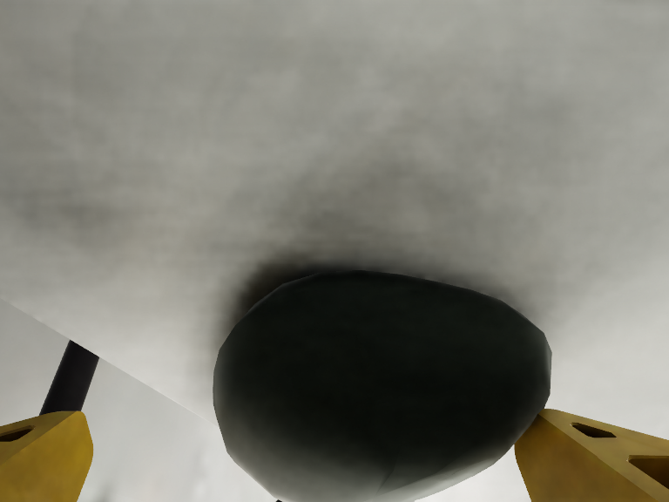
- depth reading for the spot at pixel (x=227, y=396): 3.3 inches
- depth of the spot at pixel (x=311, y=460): 3.1 inches
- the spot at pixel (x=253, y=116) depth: 1.9 inches
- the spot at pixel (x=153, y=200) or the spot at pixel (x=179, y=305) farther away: The spot at pixel (x=179, y=305)
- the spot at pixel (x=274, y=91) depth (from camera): 1.9 inches
